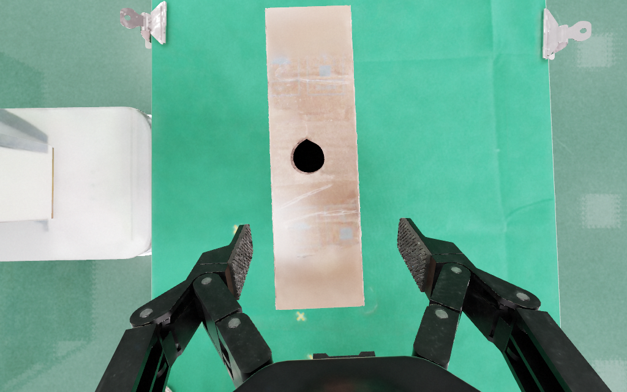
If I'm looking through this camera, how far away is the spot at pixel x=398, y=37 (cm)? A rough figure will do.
41 cm
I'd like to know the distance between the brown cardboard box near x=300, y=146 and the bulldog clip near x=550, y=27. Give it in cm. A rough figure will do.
48 cm
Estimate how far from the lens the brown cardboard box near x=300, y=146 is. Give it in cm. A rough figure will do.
20 cm
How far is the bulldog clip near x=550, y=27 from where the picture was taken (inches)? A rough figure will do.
16 in
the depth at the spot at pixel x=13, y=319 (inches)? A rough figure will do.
44 in
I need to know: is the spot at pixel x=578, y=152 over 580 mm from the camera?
yes
